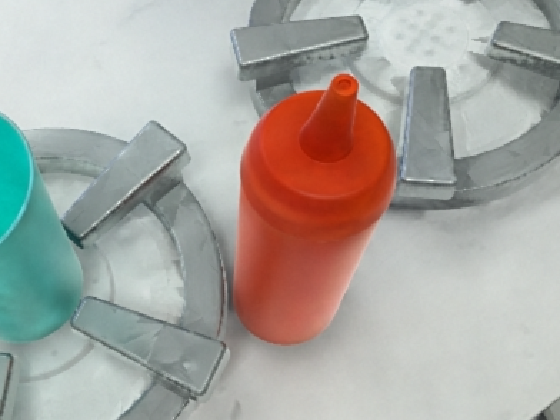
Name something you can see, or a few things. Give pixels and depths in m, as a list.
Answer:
- red squeeze bottle [305,275]: 0.168 m

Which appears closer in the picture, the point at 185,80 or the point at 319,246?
the point at 319,246

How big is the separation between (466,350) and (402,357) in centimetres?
2.1

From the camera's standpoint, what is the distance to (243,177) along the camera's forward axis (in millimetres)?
154

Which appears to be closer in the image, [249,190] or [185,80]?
[249,190]

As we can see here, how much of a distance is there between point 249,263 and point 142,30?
0.470 ft

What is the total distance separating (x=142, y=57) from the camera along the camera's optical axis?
276mm

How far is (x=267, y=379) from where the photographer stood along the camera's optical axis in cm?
21.8

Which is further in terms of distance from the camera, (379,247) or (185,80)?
(185,80)

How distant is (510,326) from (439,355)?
2.5 centimetres

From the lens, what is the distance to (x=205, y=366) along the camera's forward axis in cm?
19.2

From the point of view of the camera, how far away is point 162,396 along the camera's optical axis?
0.664ft

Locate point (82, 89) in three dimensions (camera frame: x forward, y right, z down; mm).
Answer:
(269, -79, -48)

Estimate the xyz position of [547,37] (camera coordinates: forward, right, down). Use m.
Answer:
(0.248, 0.089, -0.057)

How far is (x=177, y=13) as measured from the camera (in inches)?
11.28

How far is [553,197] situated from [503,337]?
55 mm

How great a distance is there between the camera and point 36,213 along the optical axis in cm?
16.1

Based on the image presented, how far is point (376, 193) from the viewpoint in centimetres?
14.6
